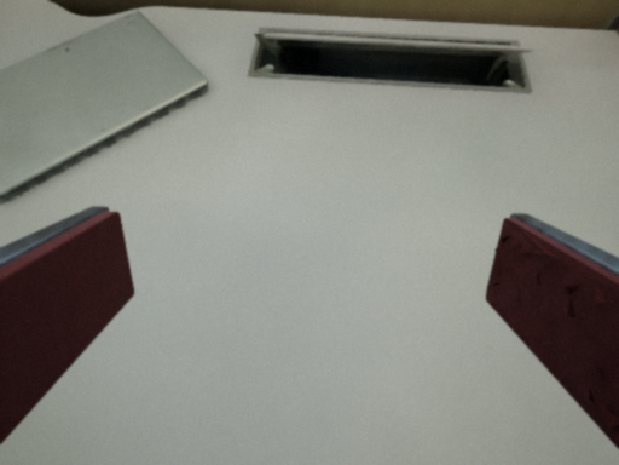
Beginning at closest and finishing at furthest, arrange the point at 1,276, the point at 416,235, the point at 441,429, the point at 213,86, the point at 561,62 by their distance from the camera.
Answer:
the point at 1,276 → the point at 441,429 → the point at 416,235 → the point at 213,86 → the point at 561,62

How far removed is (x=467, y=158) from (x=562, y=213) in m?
0.157

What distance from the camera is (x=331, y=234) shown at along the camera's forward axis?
483 millimetres

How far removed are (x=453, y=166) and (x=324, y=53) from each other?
0.378 m

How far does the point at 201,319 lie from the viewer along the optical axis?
0.429 metres

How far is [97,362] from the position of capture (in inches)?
15.97

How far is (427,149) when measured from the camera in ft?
1.811

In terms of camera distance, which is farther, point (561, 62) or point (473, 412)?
point (561, 62)

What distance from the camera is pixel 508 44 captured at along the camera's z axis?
0.667 meters

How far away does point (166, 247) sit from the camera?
0.471 m

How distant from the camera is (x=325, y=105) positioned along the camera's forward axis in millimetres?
591

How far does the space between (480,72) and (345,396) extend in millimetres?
704

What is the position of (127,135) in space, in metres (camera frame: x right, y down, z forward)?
(-0.296, -0.159, 0.558)

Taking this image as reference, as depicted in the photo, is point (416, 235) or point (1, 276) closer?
point (1, 276)

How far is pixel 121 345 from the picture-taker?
0.414 metres

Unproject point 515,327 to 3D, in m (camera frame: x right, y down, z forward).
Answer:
(0.043, 0.020, 0.071)

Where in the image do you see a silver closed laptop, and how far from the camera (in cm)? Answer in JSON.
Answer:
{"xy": [106, 93], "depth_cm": 57.0}

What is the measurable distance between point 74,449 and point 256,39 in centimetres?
69.1
